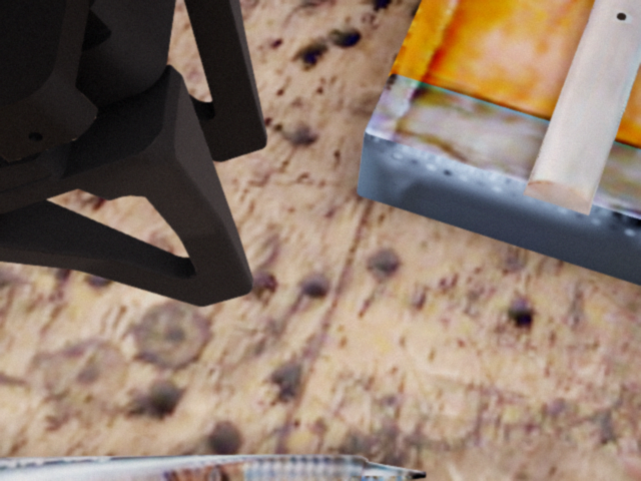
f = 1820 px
* **depth of the grey metal strip at column 573, row 132:** 50.4 centimetres.
* **distance from camera to the spot at column 561, row 254:** 52.1 centimetres.
* **distance camera to the spot at column 616, row 233:** 50.5 centimetres.
* **depth of the spot at column 0, row 173:** 33.9 centimetres.
* **the spot at column 420, row 112 depth value:** 51.4 centimetres.
